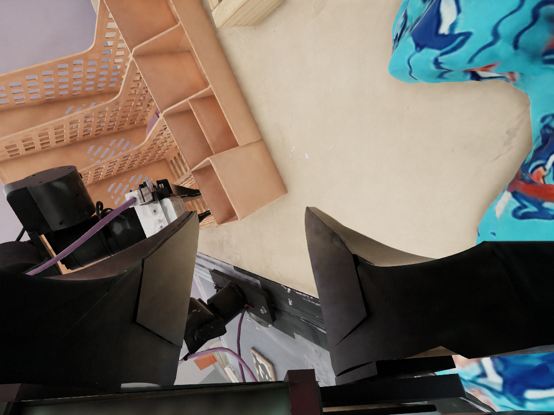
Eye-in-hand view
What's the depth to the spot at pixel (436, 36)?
Looks like 14.9 cm.
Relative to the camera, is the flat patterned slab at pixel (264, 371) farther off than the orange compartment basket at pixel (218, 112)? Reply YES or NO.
YES.
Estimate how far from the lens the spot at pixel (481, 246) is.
The depth is 3.7 cm.
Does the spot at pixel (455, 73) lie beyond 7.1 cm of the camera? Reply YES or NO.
YES.
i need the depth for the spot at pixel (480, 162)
It's 22.3 cm away.
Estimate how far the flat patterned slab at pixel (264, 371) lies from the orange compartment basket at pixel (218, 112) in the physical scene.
64.9 cm
